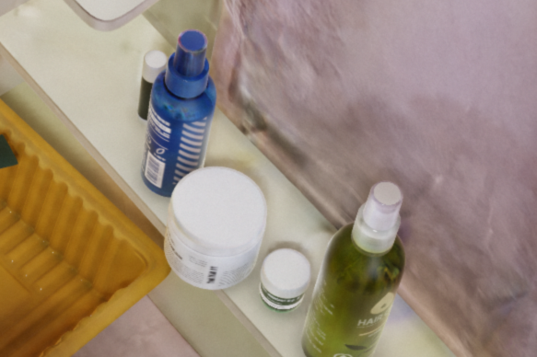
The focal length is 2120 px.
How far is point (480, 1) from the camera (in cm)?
110.3
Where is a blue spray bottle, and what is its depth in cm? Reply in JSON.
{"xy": [182, 146], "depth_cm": 134.1}
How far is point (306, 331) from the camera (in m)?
1.315
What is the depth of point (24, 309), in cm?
144.9
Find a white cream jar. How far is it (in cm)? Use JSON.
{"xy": [193, 273], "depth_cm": 134.2}
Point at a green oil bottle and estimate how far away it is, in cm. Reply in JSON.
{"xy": [340, 318], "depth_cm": 126.6}
